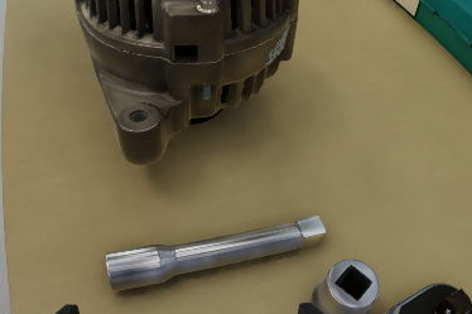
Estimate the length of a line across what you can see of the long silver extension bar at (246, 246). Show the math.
Physical span ≈ 12.2 cm
Opposite edges: (108, 272), (325, 232)
Apparent span = sqrt((325 - 108)^2 + (272 - 232)^2) = 221 px
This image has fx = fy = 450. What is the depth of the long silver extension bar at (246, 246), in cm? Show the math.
Depth = focal length * physical span / apparent span = 450 * 12.2 / 221 = 24.8 cm
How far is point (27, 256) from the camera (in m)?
0.253
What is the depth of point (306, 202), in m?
0.277
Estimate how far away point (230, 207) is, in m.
0.275
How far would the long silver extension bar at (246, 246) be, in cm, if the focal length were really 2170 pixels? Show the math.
Depth = focal length * physical span / apparent span = 2170 * 12.2 / 221 = 119.8 cm
